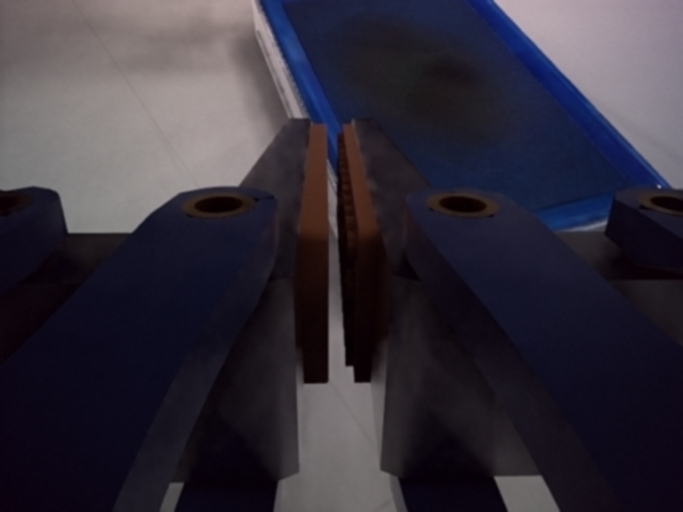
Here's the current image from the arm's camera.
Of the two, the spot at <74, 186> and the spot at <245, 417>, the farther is the spot at <74, 186>.
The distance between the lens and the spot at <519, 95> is 16cm.
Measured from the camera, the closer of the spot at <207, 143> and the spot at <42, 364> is the spot at <42, 364>.
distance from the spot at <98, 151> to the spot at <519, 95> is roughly 13cm
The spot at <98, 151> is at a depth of 16cm.
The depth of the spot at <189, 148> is 16cm.
